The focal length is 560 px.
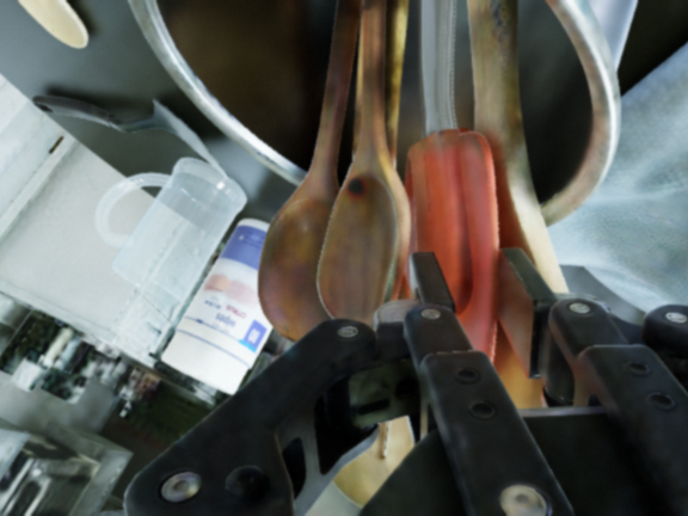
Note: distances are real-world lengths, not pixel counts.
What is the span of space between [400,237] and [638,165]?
0.719 feet

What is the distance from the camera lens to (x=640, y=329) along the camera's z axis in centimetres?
12.2

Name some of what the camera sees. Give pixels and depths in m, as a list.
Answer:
- clear mug (196, 189): 0.646 m
- white canister (220, 373): 0.683 m
- black spatula (66, 108): 0.663 m
- wooden spoon (368, 251): 0.204 m

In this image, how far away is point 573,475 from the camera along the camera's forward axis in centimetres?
8.0

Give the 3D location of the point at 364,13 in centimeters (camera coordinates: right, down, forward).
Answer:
(0.7, -8.7, 19.8)

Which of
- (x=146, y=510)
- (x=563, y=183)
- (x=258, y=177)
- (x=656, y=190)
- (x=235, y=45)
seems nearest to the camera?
(x=146, y=510)

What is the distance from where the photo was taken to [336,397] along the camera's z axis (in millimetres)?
117

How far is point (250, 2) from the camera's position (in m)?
0.210

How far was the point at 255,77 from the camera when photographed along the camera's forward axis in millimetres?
218

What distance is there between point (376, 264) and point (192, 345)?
53.0cm

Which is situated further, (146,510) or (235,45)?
(235,45)

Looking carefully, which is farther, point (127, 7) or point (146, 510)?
point (127, 7)

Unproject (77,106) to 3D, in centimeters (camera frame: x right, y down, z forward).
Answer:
(-30.3, -17.2, 65.1)

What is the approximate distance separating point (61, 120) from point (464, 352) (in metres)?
0.784

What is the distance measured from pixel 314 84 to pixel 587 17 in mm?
144

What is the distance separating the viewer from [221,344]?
0.684m

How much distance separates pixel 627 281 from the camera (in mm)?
472

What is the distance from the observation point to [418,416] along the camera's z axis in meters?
0.125
